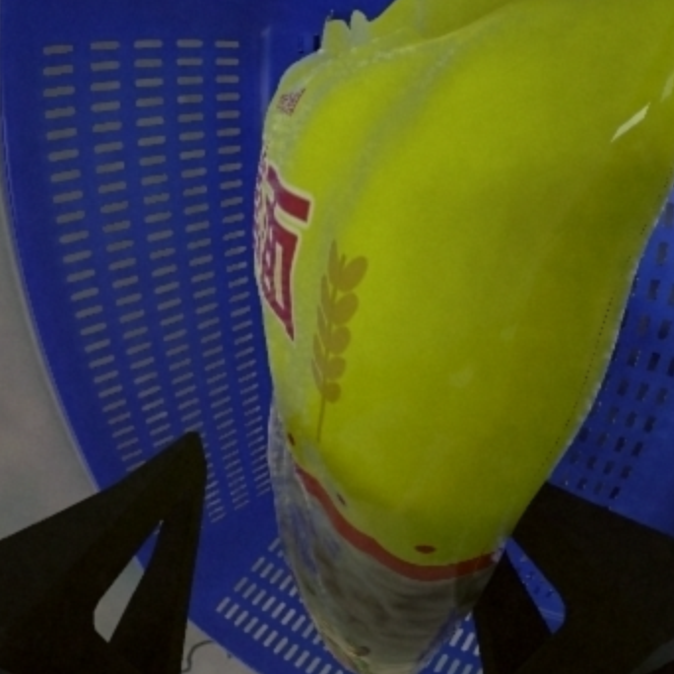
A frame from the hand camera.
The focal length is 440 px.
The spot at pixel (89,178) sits 129 millimeters from the camera.
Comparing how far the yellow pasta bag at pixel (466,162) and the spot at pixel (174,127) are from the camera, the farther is the spot at pixel (174,127).
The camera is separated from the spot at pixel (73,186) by 126 millimeters.
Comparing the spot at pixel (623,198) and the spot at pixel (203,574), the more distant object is the spot at pixel (203,574).
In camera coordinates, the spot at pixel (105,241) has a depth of 143 millimeters.
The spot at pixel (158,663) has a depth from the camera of 71 millimeters.
